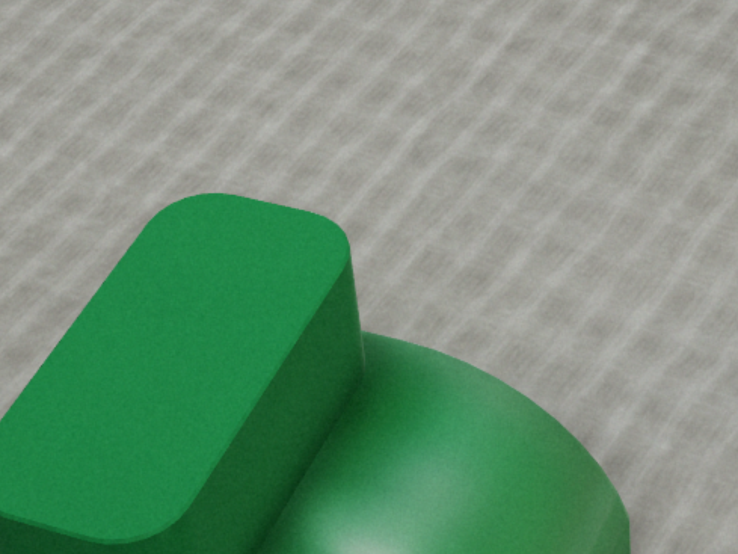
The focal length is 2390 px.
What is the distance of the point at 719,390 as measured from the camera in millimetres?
359

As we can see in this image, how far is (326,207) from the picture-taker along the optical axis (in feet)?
1.31

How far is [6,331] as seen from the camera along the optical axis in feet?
1.26

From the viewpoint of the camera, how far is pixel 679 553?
336 mm

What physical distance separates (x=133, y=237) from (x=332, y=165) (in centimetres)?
3.6

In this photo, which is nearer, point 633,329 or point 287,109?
point 633,329

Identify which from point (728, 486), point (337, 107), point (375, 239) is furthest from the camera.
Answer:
point (337, 107)

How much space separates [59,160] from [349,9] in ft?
0.21

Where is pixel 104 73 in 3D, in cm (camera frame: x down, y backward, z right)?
(-3.7, -43.3, -4.8)

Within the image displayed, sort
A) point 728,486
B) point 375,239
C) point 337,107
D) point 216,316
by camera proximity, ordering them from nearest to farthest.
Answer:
point 216,316
point 728,486
point 375,239
point 337,107

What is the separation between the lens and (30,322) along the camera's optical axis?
0.39m

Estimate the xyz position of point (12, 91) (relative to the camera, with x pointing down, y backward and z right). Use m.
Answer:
(-0.033, -0.432, -0.064)

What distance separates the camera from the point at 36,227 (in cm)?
40.3

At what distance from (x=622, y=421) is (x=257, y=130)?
9.6 cm

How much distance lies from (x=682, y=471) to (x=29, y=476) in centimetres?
10.9

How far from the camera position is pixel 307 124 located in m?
0.42

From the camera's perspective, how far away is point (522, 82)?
0.42 meters

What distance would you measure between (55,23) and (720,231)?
13.6cm

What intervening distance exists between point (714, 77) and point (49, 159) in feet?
0.38

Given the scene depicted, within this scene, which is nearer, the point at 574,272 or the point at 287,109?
the point at 574,272

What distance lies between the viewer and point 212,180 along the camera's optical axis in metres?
0.41

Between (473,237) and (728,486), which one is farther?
(473,237)

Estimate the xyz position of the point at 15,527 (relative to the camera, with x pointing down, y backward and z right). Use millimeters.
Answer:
(29, -277, -41)
